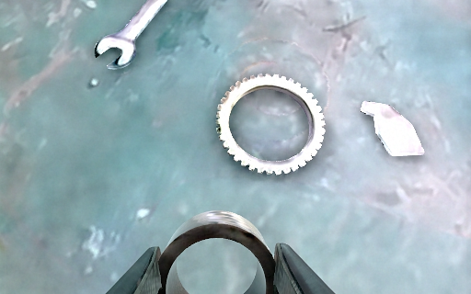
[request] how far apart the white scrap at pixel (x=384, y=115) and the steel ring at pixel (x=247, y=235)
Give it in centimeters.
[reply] ~18.7 cm
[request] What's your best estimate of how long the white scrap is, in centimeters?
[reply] ~4.7 cm
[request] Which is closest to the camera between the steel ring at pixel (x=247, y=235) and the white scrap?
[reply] the steel ring
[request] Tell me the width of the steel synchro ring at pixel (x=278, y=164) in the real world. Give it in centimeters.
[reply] ~8.0 cm
